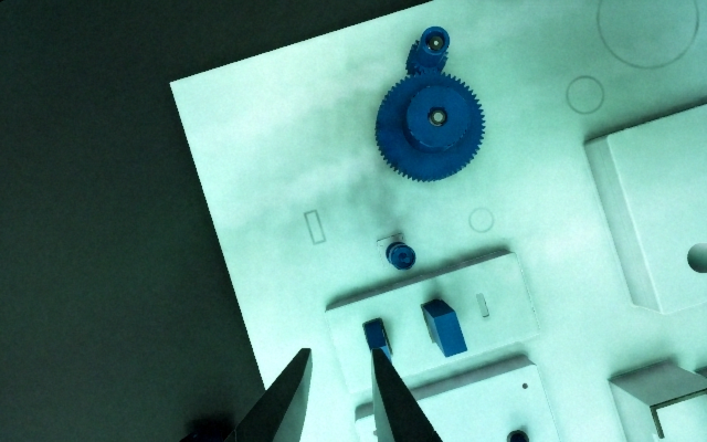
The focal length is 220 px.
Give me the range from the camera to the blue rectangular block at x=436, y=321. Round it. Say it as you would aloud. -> eleven centimetres
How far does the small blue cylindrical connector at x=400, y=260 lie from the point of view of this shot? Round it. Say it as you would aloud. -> eleven centimetres
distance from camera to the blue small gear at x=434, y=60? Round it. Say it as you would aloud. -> twelve centimetres
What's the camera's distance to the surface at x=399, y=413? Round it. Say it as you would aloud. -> six centimetres
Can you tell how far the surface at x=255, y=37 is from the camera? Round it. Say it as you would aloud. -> fourteen centimetres
